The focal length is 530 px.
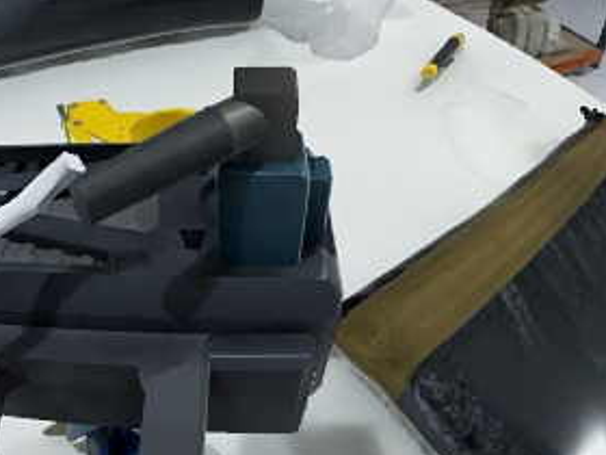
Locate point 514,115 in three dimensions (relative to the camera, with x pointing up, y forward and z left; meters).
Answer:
(0.126, 0.579, -0.247)

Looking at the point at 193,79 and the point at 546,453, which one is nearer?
the point at 546,453

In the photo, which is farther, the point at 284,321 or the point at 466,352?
the point at 466,352

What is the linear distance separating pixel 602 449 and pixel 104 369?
0.910 feet

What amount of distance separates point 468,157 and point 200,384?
489mm

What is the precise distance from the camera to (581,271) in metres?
0.33

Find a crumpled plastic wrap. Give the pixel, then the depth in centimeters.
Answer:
(349, 40), 62.1 centimeters

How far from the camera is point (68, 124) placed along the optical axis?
399 mm

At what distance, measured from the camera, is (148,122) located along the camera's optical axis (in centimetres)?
42.2

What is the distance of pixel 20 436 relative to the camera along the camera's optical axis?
0.27 meters

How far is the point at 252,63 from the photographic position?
0.61 metres

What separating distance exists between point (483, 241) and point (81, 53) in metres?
0.53

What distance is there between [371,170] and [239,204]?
42.8 centimetres

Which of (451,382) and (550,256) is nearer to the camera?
(451,382)

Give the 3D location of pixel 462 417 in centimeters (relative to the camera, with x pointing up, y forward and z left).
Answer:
(-9.6, 25.6, -8.4)

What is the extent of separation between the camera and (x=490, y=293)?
0.31 m

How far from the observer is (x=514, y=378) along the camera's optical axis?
0.893 ft

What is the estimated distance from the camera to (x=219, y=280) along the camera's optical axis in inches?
2.49
